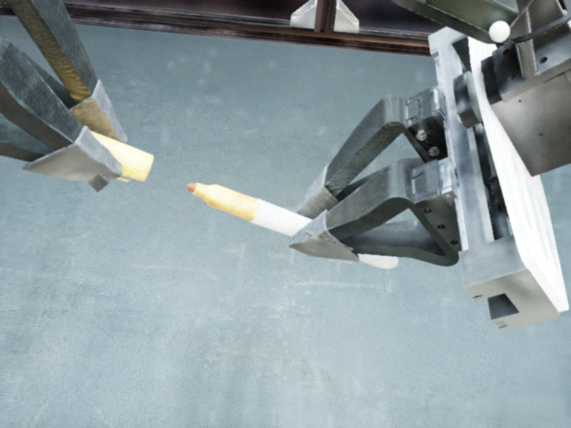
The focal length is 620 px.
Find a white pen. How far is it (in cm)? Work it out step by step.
Location: (283, 221)
Opposite edges: (243, 218), (251, 197)
Size in pixels = √((251 - 243)² + (218 - 197)²) = 22 px
Real size ≈ 1.1 cm
Distance = focal length × real size / size in pixels = 620 × 1.1 / 22 = 31.0 cm
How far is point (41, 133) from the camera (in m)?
0.234
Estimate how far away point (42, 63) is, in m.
0.674
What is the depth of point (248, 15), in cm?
73.4
